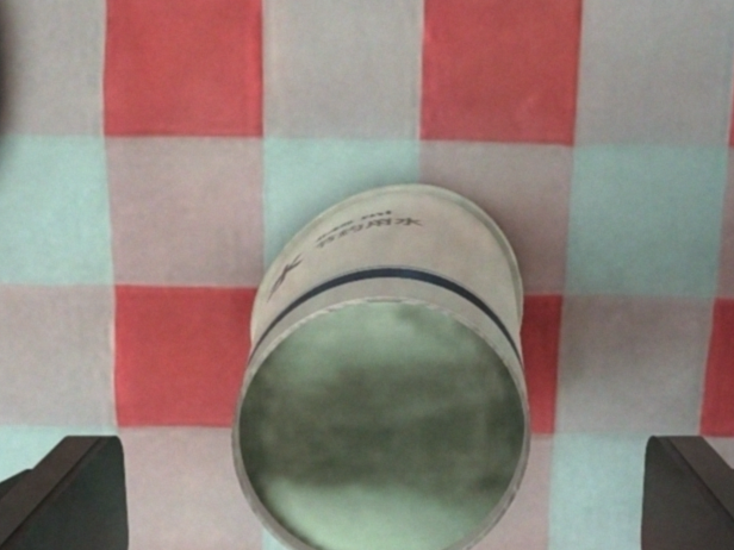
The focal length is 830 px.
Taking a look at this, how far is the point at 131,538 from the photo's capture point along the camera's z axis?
0.787 ft

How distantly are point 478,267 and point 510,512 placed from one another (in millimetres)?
95

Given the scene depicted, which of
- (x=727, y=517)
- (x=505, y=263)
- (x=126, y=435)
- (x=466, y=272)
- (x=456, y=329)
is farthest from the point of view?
(x=126, y=435)

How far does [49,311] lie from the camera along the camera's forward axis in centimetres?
23.1

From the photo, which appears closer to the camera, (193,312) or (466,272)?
(466,272)

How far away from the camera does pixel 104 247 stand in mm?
227

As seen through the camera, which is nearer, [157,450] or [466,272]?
[466,272]

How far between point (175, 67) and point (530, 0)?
0.093 metres

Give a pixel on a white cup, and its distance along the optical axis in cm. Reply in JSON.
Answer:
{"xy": [366, 316], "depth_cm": 14.3}

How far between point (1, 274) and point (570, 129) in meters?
0.157

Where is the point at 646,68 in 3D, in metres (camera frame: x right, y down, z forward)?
(0.072, -0.053, 0.211)

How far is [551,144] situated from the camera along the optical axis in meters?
0.216

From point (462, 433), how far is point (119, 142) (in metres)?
0.125

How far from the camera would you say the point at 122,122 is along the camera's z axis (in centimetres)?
21.6

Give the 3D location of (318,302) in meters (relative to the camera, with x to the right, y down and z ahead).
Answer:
(-0.008, 0.005, 0.143)

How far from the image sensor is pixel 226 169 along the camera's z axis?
22.2cm

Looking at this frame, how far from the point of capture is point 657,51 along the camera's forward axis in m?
0.210

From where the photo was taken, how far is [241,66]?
21.6cm
